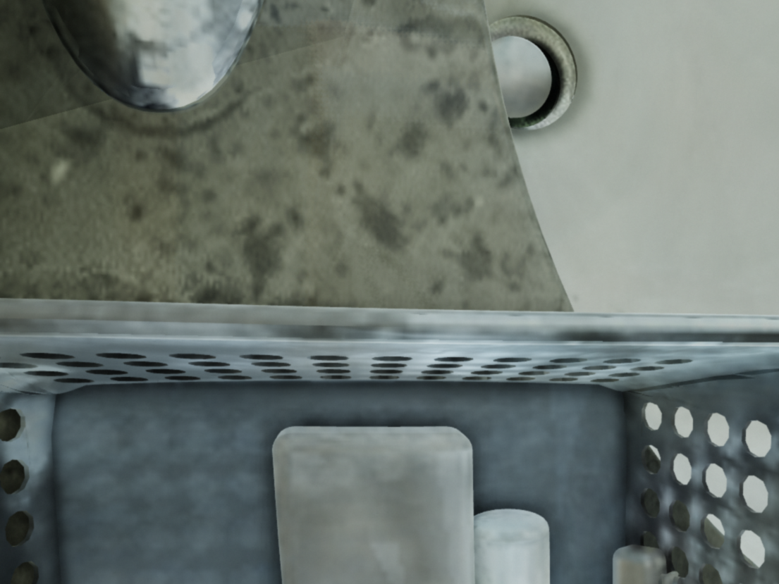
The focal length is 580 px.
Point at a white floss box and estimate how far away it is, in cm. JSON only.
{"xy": [390, 578], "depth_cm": 11.2}
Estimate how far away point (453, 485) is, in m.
0.112
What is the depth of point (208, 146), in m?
0.123
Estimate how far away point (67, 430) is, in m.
0.120
